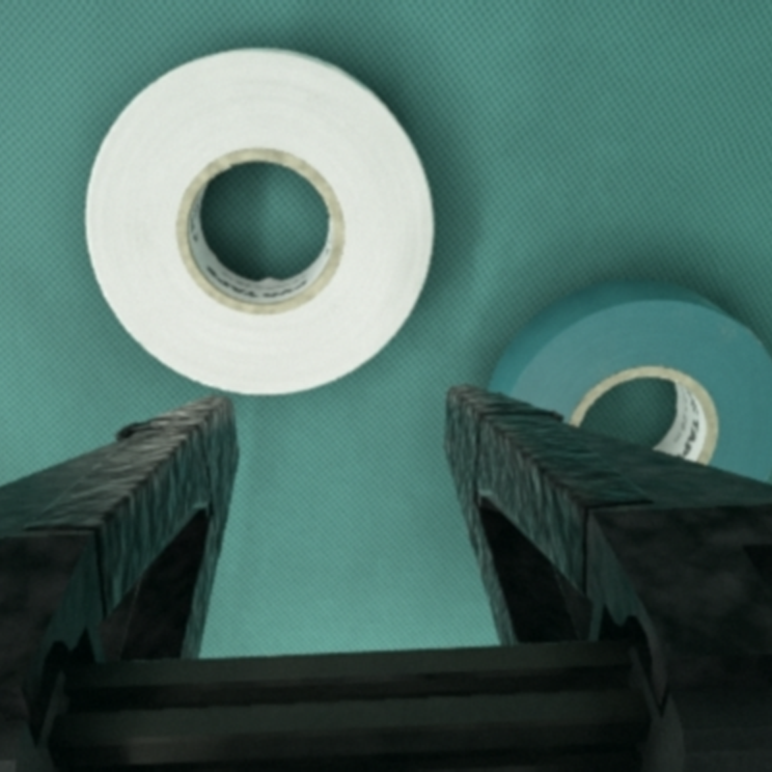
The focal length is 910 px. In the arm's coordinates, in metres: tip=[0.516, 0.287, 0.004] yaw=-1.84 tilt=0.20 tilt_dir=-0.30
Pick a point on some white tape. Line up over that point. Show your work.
White tape: pixel (134, 207)
Going straight down, the gripper lands at: (336, 335)
Offset right in the image: about -0.044 m
Offset up in the image: about 0.030 m
Image right, in the arm's axes = (cos(yaw), sin(yaw)) = (cos(-1.84), sin(-1.84)) = (-0.266, -0.964)
Image up, in the arm's axes = (-sin(yaw), cos(yaw)) = (0.964, -0.266)
Move = offset right * image right + offset up * image up = -0.044 * (-0.266, -0.964) + 0.030 * (0.964, -0.266) = (0.041, 0.034) m
Target = tip + move = (0.516, 0.287) + (0.041, 0.034) = (0.557, 0.321) m
Distance to move = sqrt(0.041^2 + 0.034^2) = 0.053 m
Lined up before the move (within 0.02 m)? 0.053 >= 0.02, so no
